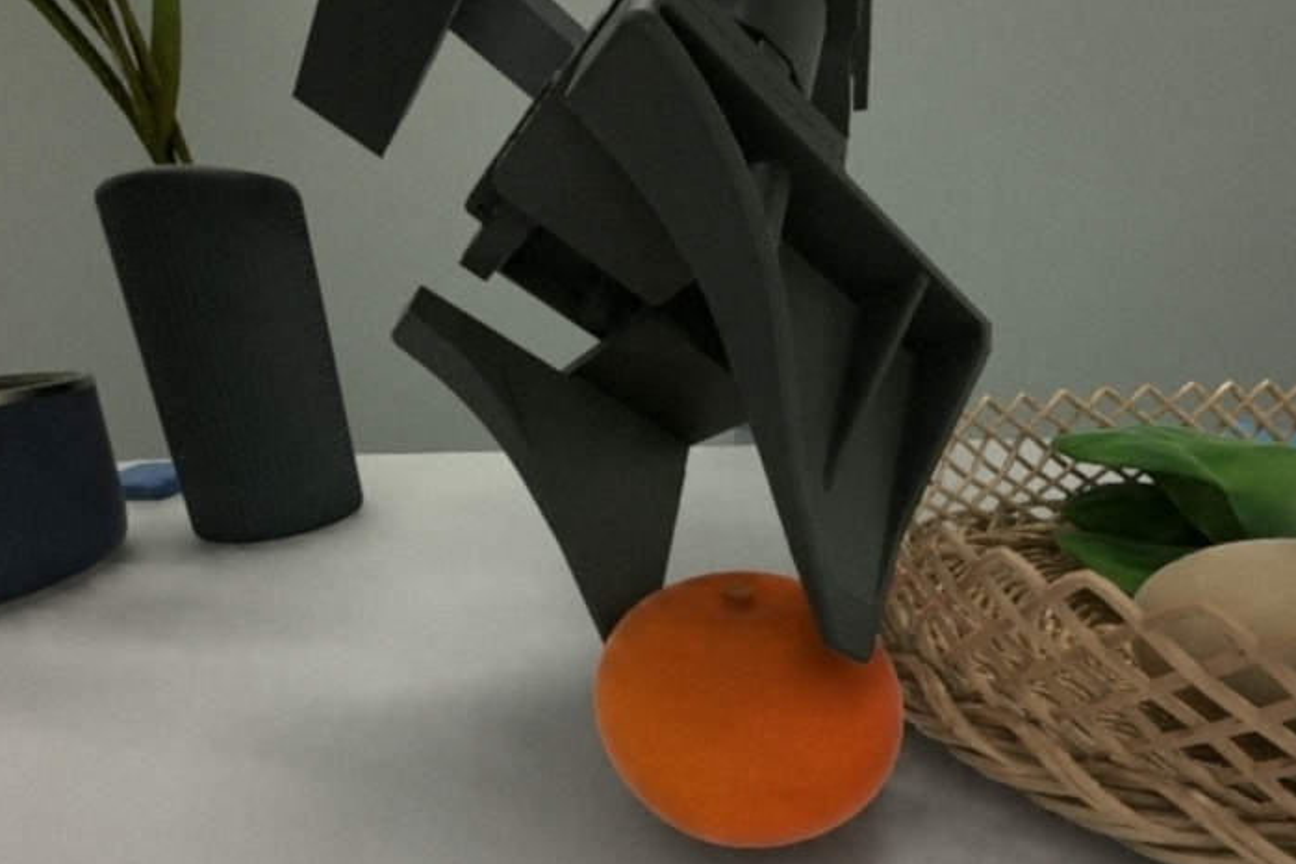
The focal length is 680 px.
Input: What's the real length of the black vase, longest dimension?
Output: 19.0 cm.
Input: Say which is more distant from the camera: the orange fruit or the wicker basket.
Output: The wicker basket.
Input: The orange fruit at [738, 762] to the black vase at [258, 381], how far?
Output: 33.7 cm.
